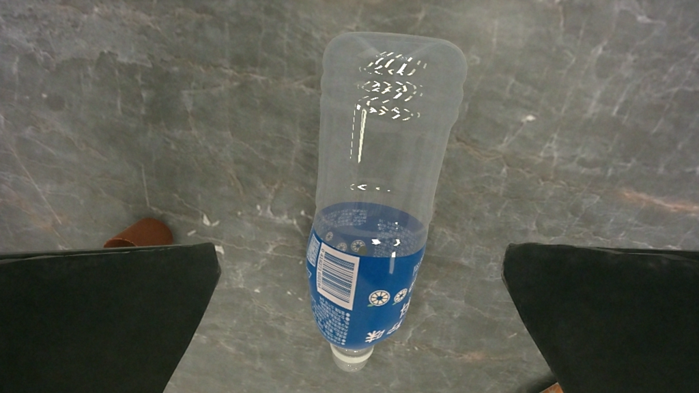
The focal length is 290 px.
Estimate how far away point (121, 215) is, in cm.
21.8
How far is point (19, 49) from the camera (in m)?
0.174
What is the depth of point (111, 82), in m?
0.178
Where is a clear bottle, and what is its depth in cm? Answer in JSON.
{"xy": [356, 244], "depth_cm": 14.1}
